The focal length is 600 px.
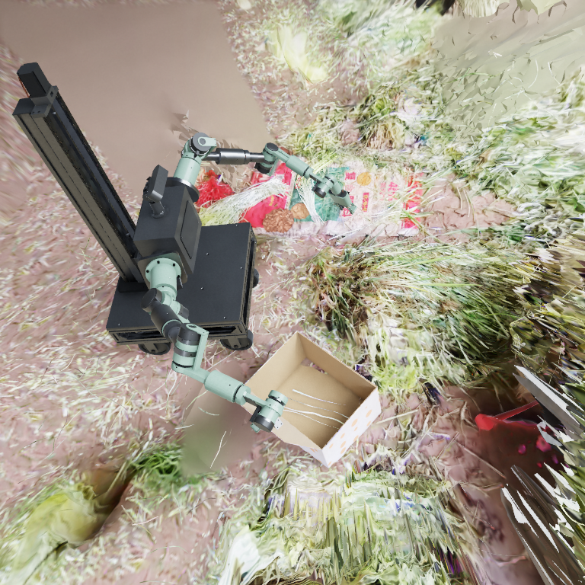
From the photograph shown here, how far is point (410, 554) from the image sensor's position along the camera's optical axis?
6.856 ft

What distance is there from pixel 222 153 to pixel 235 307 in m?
0.713

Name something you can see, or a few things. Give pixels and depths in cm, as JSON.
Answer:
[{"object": "open cardboard box", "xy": [334, 440], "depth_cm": 222.2}]

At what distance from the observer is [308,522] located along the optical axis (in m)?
2.214

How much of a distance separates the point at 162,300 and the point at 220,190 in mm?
1462

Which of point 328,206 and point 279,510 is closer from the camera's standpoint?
point 279,510

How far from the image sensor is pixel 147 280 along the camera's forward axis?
7.415 ft

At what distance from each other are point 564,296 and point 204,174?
2.270 metres

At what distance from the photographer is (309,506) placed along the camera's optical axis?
2231mm

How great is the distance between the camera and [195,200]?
2530mm

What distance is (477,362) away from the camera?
8.017ft

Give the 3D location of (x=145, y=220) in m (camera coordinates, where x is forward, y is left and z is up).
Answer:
(2.289, 0.561, 0.274)

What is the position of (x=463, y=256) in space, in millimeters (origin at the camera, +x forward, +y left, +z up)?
(2615, -744, 157)

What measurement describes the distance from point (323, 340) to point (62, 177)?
1267mm

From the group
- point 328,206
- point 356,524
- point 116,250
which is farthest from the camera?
point 328,206

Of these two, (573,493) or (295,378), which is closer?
(573,493)

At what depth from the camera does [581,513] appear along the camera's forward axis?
1565 millimetres

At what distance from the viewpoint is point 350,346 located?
2.655 m
